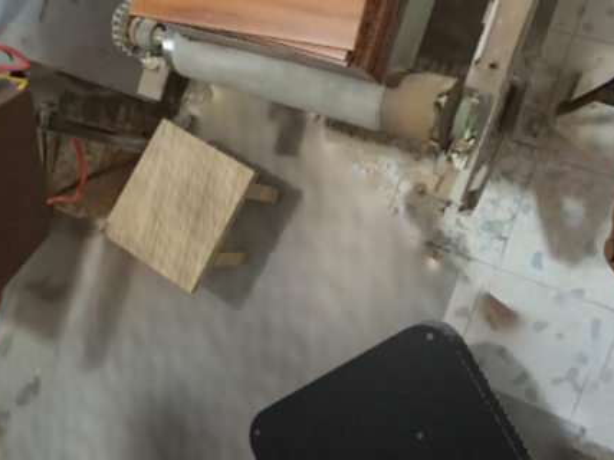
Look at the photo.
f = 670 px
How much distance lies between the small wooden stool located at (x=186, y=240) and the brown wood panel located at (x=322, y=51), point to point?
0.82 meters
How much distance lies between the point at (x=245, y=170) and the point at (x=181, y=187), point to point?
0.17 meters
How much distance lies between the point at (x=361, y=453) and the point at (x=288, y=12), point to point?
0.85 meters
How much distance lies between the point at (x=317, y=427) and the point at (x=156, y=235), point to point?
0.62 meters
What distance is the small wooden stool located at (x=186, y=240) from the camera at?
1.61 meters
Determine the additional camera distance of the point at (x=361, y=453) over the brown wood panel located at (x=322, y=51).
0.42 meters
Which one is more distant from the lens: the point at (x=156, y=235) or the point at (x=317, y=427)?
the point at (x=156, y=235)
